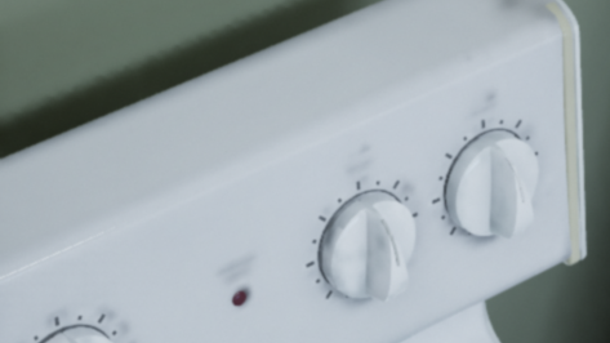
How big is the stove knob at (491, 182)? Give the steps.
True size ≈ 5.1 cm
Endpoints: (486, 235), (497, 133)
Size in pixels = √((497 - 486)² + (235 - 133)²) = 103 px
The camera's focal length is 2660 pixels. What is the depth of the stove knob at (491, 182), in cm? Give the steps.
Distance = focal length × true size / size in pixels = 2660 × 5.1 / 103 = 131.7 cm
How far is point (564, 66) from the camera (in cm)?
127.4
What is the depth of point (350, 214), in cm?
121.4
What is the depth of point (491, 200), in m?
1.259
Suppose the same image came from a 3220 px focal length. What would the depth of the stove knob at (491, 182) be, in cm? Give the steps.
Distance = focal length × true size / size in pixels = 3220 × 5.1 / 103 = 159.4 cm
